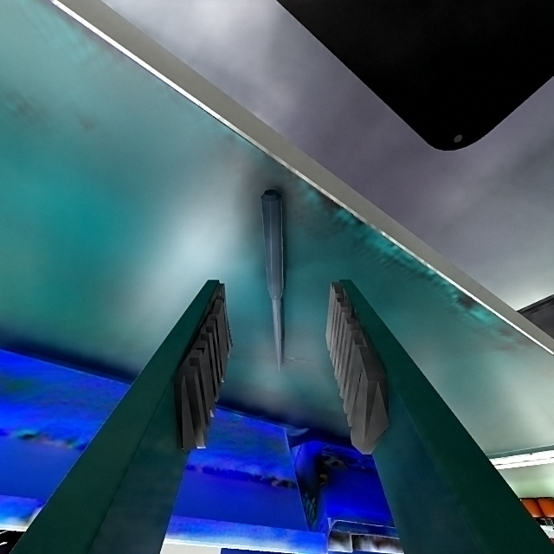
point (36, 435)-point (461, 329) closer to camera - Point (461, 329).
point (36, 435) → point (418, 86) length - 591 mm.
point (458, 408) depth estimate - 226 mm.
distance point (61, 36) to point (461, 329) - 205 mm.
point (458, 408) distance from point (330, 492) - 152 mm.
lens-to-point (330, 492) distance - 264 mm.
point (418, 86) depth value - 399 mm.
